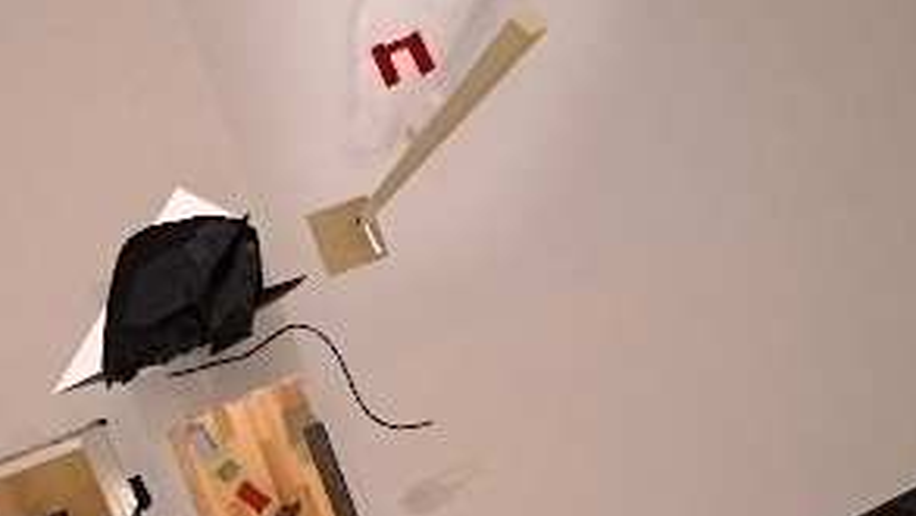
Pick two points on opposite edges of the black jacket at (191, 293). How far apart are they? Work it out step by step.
Real size ~ 27.3 cm
Edges: (169, 222), (212, 356)
Size in the image = sqrt((212 - 169)**2 + (356 - 222)**2) = 141 px
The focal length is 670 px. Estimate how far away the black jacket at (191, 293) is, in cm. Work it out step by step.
Distance from the camera = focal length * real size / size in the image = 670 * 27.3 / 141 = 129.7 cm
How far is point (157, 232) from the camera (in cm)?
127.7
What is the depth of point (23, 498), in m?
1.534
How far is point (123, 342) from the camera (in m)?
1.226
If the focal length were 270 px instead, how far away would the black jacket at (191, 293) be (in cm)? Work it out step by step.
Distance from the camera = focal length * real size / size in the image = 270 * 27.3 / 141 = 52.3 cm
